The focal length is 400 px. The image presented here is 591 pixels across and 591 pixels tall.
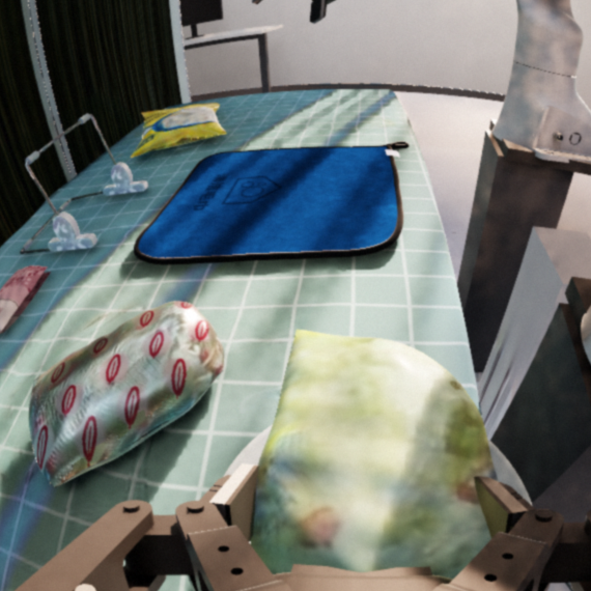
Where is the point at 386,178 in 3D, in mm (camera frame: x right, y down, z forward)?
(111, -151, 483)

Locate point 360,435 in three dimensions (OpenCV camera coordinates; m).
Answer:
(0.021, 0.047, 0.124)

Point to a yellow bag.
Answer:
(164, 125)

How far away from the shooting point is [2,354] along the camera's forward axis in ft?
1.112

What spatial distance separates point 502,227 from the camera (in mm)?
640

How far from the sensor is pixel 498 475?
0.189 metres

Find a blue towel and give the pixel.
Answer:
(363, 214)

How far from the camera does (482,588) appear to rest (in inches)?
1.99

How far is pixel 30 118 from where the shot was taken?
0.784 metres

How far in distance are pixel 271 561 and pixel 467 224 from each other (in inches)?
67.50

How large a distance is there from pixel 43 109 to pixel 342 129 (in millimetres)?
790

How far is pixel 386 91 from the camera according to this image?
891 mm

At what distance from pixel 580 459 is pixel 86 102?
1312 mm

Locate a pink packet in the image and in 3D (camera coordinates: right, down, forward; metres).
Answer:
[18,301], at (-0.319, -0.002, 0.379)

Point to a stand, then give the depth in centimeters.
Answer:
[61,226], 43.7 centimeters

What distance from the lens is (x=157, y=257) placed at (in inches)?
15.96

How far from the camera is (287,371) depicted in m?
0.170

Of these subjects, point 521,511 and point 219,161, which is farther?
point 219,161

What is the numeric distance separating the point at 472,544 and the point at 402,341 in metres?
0.199

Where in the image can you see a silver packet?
(157, 366)

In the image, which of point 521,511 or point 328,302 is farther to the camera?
point 328,302

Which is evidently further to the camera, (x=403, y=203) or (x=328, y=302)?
(x=403, y=203)
